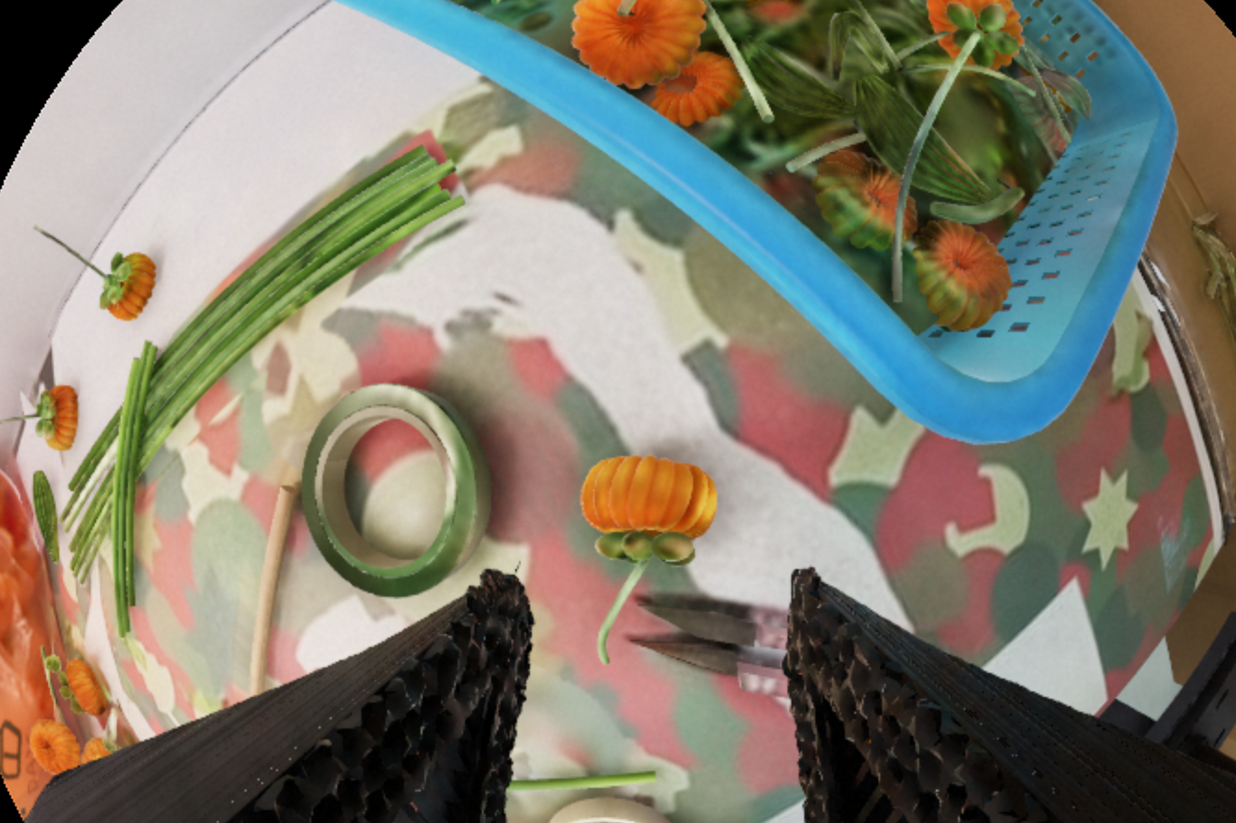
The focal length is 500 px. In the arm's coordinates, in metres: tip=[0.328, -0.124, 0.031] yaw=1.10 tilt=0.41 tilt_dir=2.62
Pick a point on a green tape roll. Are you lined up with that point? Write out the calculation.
Green tape roll: pixel (334, 440)
Spot straight below the gripper: (655, 545)
Gap right in the picture: about -0.095 m
Gap up in the picture: about 0.032 m
Picture right, in the arm's axes = (cos(yaw), sin(yaw)) = (cos(1.10), sin(1.10)) = (0.454, 0.891)
Picture up, in the arm's axes = (-sin(yaw), cos(yaw)) = (-0.891, 0.454)
Move = gap right * picture right + gap up * picture up = -0.095 * (0.454, 0.891) + 0.032 * (-0.891, 0.454) = (-0.072, -0.070) m
Goal = tip + move = (0.328, -0.124) + (-0.072, -0.070) = (0.256, -0.194) m
Distance to move = sqrt((-0.072)^2 + (-0.070)^2) = 0.100 m
Lined up (within 0.02 m)? 0.100 >= 0.02, so no
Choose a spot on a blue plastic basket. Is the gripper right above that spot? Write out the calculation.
Blue plastic basket: pixel (721, 199)
Spot straight below the gripper: (655, 545)
Gap right in the picture: about 0.012 m
Gap up in the picture: about 0.070 m
Picture right, in the arm's axes = (cos(yaw), sin(yaw)) = (cos(1.10), sin(1.10)) = (0.454, 0.891)
Picture up, in the arm's axes = (-sin(yaw), cos(yaw)) = (-0.891, 0.454)
Move = gap right * picture right + gap up * picture up = 0.012 * (0.454, 0.891) + 0.070 * (-0.891, 0.454) = (-0.057, 0.042) m
Goal = tip + move = (0.328, -0.124) + (-0.057, 0.042) = (0.271, -0.082) m
Distance to move = sqrt((-0.057)^2 + 0.042^2) = 0.071 m
Lined up (within 0.02 m)? 0.071 >= 0.02, so no
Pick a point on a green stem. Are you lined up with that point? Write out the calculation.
Green stem: pixel (419, 180)
Spot straight below the gripper: (655, 545)
Gap right in the picture: about -0.077 m
Gap up in the picture: about 0.118 m
Picture right, in the arm's axes = (cos(yaw), sin(yaw)) = (cos(1.10), sin(1.10)) = (0.454, 0.891)
Picture up, in the arm's axes = (-sin(yaw), cos(yaw)) = (-0.891, 0.454)
Move = gap right * picture right + gap up * picture up = -0.077 * (0.454, 0.891) + 0.118 * (-0.891, 0.454) = (-0.140, -0.015) m
Goal = tip + move = (0.328, -0.124) + (-0.140, -0.015) = (0.188, -0.139) m
Distance to move = sqrt((-0.140)^2 + (-0.015)^2) = 0.141 m
Lined up (within 0.02 m)? 0.141 >= 0.02, so no
